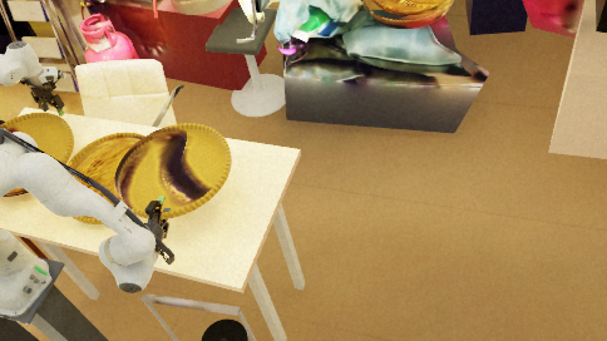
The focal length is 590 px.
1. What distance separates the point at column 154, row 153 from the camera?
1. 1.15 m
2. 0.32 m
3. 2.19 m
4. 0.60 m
3
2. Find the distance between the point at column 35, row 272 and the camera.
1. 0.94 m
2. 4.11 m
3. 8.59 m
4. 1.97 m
4
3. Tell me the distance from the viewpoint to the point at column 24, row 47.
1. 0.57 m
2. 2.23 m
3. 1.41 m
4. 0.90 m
2
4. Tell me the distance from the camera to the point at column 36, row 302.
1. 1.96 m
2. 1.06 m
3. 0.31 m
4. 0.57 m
1
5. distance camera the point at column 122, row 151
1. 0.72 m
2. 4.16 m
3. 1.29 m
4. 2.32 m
4
